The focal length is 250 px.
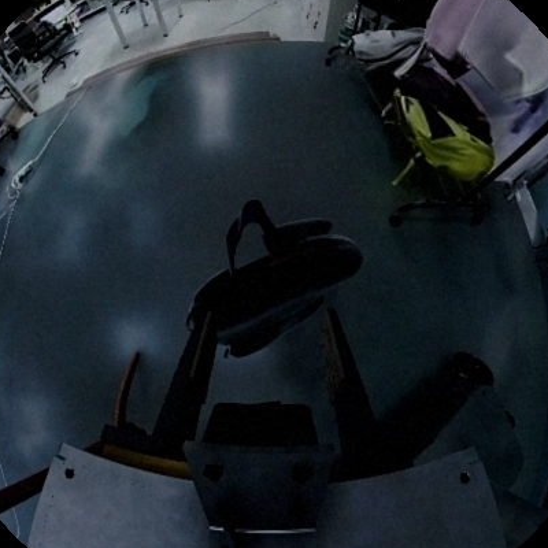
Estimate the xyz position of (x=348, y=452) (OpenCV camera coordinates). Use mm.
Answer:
(30, 71, 79)

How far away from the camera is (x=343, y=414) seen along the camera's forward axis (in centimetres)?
9.3

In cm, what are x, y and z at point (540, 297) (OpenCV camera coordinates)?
(133.2, 11.1, 74.1)

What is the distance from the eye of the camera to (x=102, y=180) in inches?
33.40

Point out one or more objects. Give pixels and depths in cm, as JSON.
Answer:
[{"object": "black backpack", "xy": [291, 292], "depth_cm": 29.5}, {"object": "yellow-green bag", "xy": [430, 140], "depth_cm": 59.5}]

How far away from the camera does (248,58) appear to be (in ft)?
3.423

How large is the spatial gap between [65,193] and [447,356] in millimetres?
1709

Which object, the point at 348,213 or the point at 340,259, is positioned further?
the point at 348,213

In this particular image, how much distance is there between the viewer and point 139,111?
94.5 cm

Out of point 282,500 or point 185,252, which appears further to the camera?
point 185,252

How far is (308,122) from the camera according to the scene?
907 mm

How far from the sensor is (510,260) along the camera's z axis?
781 millimetres

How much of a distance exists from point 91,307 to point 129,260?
229 millimetres

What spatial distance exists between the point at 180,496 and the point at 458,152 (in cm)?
91.9

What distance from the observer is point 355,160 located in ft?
2.829

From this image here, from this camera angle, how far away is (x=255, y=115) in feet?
3.002

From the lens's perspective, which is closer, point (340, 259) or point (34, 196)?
point (340, 259)

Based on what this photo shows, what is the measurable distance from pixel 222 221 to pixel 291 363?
49.5 cm
